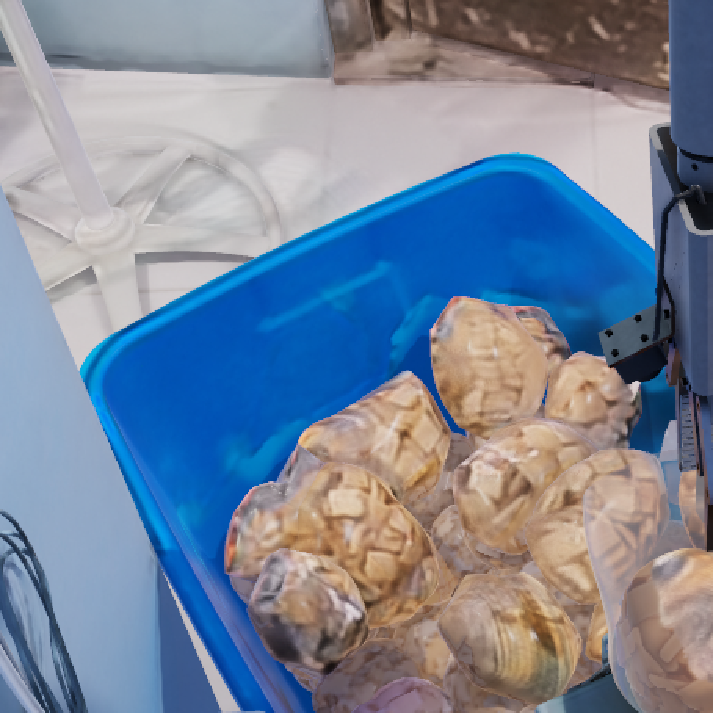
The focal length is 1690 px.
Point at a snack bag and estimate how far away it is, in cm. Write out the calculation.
Location: (536, 657)
Opposite edges: (448, 603), (574, 666)
Size in the image = √((574 − 448)² + (666 − 603)²) = 141 px
Actual size ≈ 13.2 cm
Depth = focal length × actual size / size in the image = 1690 × 13.2 / 141 = 158.2 cm
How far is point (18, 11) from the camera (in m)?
2.078
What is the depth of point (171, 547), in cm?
152.0
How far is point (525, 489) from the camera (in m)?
1.676
